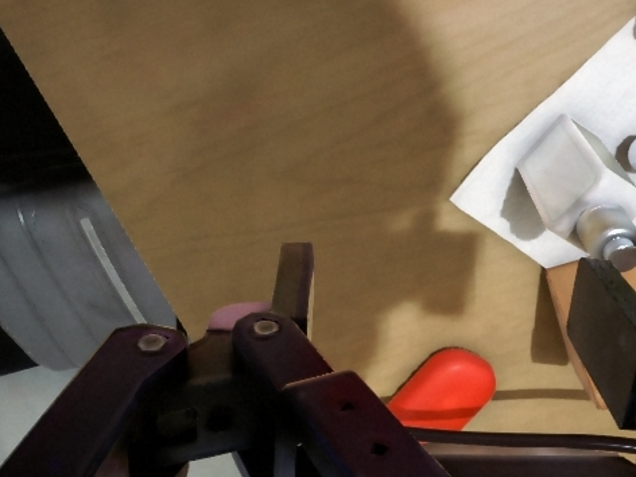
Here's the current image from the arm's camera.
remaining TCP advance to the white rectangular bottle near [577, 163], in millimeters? 94
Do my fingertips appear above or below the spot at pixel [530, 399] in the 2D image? above
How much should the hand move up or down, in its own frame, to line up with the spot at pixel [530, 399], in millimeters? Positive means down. 161
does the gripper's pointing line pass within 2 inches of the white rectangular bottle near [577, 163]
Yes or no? no
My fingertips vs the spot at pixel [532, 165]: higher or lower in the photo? lower
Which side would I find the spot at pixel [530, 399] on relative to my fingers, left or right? right
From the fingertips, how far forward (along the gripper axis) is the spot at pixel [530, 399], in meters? 0.166
